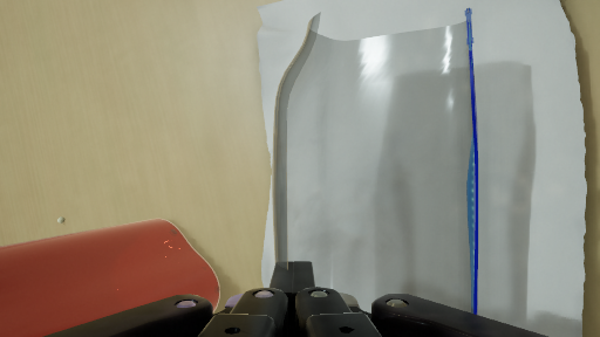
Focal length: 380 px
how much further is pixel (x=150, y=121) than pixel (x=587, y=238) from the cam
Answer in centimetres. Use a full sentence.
The camera's distance to pixel (x=150, y=121) is greater than its distance to pixel (x=587, y=238) by 9.8 cm.
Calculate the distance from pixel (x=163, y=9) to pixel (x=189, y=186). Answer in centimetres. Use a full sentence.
The real-world distance between pixel (x=163, y=9) and pixel (x=189, y=186) is approximately 11.8 cm.
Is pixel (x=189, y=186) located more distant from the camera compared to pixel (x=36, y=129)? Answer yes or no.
No.
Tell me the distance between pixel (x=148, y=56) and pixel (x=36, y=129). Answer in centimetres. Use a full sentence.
A string stretched from pixel (x=148, y=56) to pixel (x=36, y=129) would measure 12.8 cm.
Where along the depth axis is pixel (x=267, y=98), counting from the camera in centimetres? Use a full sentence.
Pixel (x=267, y=98) appears at a camera distance of 21.4 cm.
